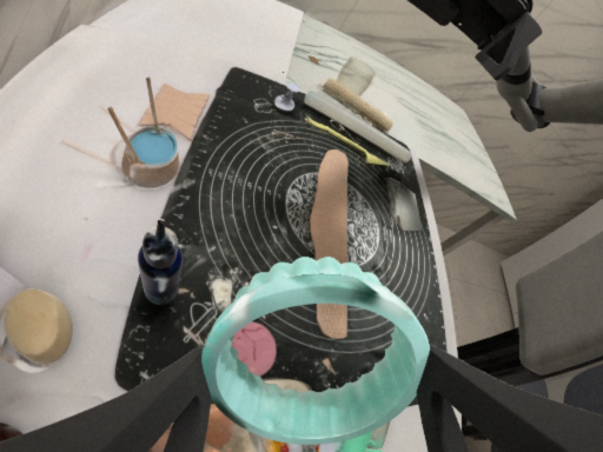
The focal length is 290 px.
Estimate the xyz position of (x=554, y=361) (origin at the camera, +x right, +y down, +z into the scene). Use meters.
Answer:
(0.362, 0.195, 0.277)

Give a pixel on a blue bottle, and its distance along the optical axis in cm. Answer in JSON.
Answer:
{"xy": [154, 278], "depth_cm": 17.3}

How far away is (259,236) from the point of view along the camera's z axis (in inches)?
12.70

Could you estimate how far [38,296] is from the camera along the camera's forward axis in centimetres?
16.4

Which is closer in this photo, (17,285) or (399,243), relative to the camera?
(17,285)

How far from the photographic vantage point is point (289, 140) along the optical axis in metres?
0.426

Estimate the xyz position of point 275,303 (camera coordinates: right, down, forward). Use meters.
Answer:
(-0.006, 0.018, 0.066)

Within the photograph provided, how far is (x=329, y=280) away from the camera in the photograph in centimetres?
6.8

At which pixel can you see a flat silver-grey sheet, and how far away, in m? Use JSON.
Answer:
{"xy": [399, 197], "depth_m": 0.468}

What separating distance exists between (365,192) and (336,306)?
0.200 meters

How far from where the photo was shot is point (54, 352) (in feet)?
0.525

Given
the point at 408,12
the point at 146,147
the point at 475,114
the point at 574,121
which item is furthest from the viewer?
the point at 475,114

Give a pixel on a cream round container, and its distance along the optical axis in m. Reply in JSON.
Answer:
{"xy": [30, 330], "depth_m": 0.149}

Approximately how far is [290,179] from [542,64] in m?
1.303

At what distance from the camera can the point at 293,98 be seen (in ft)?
1.619

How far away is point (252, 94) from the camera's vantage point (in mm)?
448

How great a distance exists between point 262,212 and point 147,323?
177 mm

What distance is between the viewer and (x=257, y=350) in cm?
24.9

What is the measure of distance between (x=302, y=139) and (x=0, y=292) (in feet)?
1.423

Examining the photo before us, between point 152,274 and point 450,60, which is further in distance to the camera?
point 450,60

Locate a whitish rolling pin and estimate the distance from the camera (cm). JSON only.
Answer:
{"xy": [371, 133], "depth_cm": 50.2}

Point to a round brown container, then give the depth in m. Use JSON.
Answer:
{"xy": [147, 152], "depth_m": 0.278}

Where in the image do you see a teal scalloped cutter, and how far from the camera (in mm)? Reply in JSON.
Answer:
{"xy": [289, 280], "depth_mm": 69}
